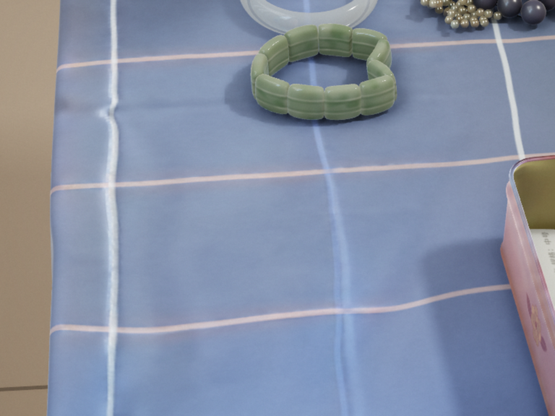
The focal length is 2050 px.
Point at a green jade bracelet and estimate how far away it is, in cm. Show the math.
Pixel: (277, 93)
Edges: (250, 71), (390, 71)
Size in pixels = 390 − 250 = 140 px
Real size ≈ 7.0 cm
Depth = focal length × real size ÷ size in pixels = 2050 × 7.0 ÷ 140 = 102.5 cm
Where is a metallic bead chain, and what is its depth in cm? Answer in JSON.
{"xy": [459, 6], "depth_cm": 108.7}
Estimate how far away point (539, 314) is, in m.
0.895
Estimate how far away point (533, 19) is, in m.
1.077
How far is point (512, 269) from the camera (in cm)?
94.4
